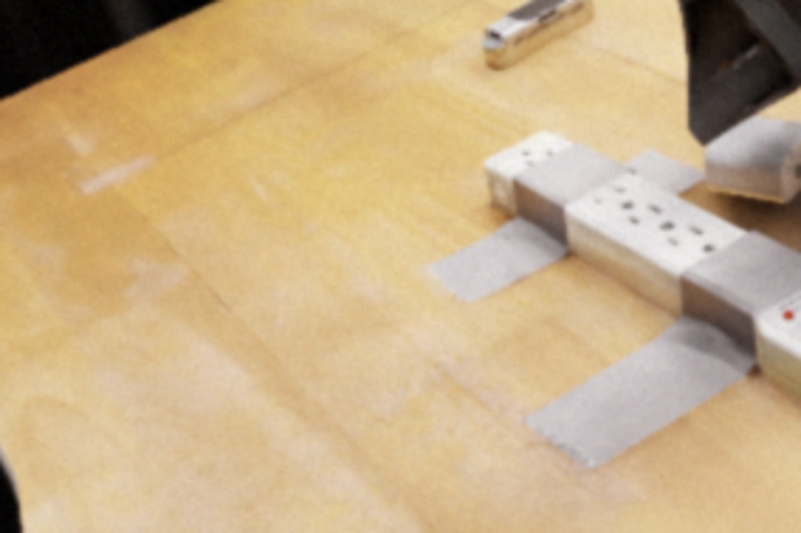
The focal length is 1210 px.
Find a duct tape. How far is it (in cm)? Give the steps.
Pixel: (700, 337)
Edge pixels: (681, 273), (745, 374)
Size in pixels = sqrt((745 - 681)^2 + (374 - 273)^2) = 120 px
Actual size: about 5.3 cm
Depth = focal length * actual size / size in pixels = 1210 * 5.3 / 120 = 53.4 cm
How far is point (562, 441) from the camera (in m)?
0.519
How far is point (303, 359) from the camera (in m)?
0.616
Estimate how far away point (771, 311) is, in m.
0.506
